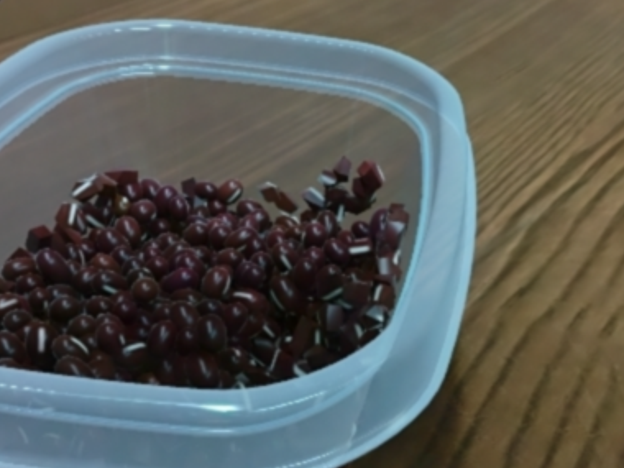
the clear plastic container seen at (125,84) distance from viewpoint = 279 mm.
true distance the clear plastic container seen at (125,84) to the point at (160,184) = 29 mm.
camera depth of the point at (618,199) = 363 mm.
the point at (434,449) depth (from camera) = 246 mm.
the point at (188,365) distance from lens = 207 mm.
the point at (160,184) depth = 287 mm.
